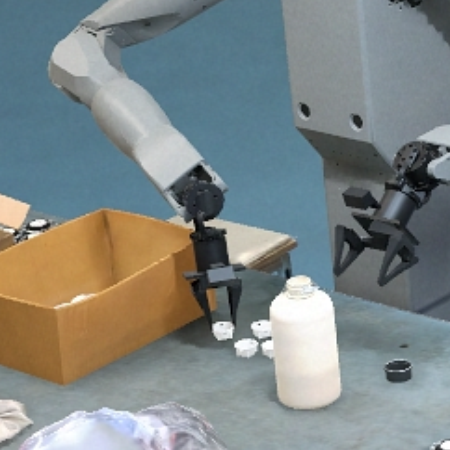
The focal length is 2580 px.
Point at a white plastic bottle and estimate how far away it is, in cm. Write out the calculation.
Pixel: (313, 322)
Opposite edges: (298, 275), (310, 408)
Size in the image = sqrt((310 - 298)^2 + (408 - 275)^2) = 134 px
Physical size: about 21.5 cm
Depth = focal length * physical size / size in the image = 2580 * 21.5 / 134 = 414.0 cm
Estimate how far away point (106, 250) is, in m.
4.654
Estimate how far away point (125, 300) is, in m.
4.341
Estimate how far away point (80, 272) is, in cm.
461.3
